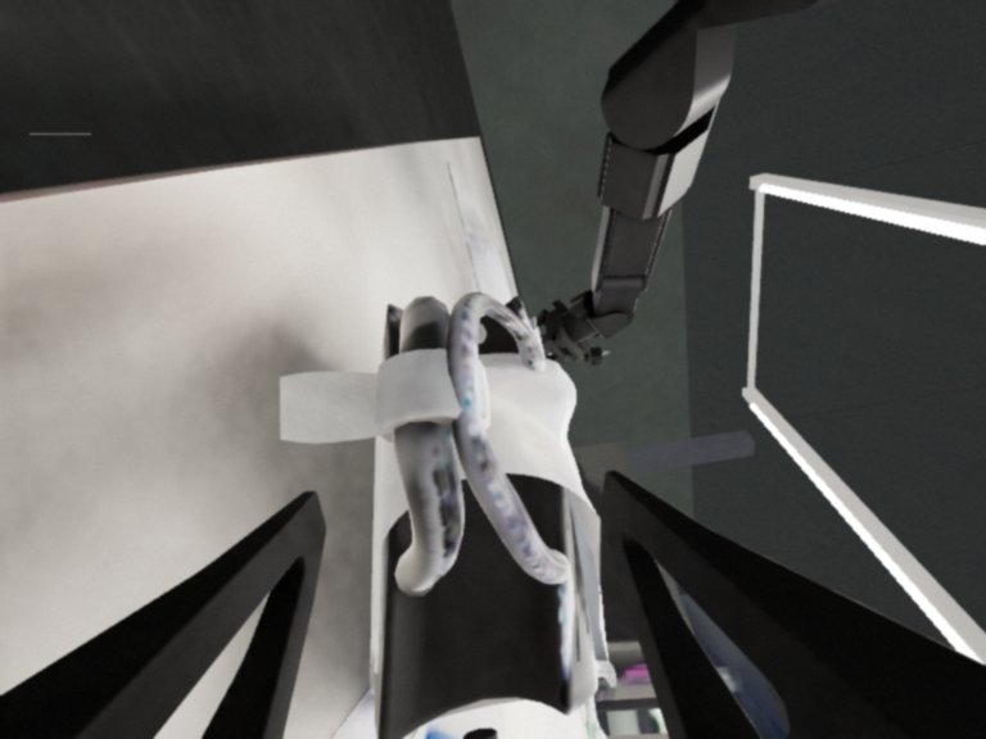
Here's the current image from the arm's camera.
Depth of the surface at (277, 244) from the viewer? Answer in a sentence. It's roughly 231 mm from the lens.
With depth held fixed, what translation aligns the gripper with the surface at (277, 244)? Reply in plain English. 99 mm left and 36 mm up to line up with the surface at (277, 244).
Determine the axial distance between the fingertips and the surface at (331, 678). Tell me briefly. Close to 35 mm.
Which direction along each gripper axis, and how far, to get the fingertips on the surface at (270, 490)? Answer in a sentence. The hand-frame displacement from the fingertips to the surface at (270, 490) is 89 mm left, 56 mm down and 69 mm forward.
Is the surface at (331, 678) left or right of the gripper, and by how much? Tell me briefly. Roughly 70 mm left for the surface at (331, 678).
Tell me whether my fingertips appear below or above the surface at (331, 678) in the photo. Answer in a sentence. In the photo, the fingertips are above the surface at (331, 678).
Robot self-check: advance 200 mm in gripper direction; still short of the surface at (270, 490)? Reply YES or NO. NO
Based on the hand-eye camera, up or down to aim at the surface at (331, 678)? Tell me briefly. Down from the camera's view.
